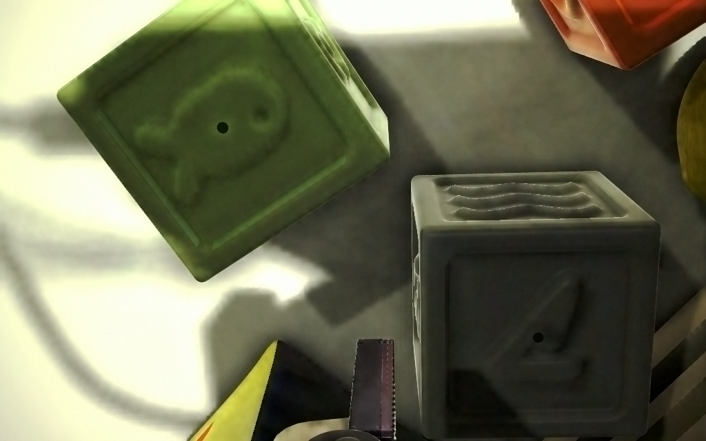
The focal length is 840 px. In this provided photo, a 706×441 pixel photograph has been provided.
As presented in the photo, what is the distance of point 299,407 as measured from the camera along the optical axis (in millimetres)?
219

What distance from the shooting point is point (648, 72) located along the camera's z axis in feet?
0.76

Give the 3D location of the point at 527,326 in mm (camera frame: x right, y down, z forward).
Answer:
(40, 25, 193)

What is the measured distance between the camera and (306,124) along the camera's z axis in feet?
0.60

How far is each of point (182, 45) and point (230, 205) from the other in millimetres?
37

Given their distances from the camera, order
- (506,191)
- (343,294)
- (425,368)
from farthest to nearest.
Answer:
(343,294) → (506,191) → (425,368)

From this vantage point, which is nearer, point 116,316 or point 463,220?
point 463,220

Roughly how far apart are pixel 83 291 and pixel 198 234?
0.259 feet

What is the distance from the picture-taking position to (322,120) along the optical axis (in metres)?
0.18

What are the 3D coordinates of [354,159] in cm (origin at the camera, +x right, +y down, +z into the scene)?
(0.0, -1.3, 18.4)

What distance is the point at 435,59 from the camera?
23.1 centimetres

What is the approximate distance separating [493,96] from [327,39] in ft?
0.17

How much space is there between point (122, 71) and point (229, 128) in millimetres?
26

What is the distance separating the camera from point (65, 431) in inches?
10.50

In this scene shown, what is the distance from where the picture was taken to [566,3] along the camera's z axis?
19.3cm

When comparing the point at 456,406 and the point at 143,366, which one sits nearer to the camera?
the point at 456,406

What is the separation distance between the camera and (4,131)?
24.0 cm
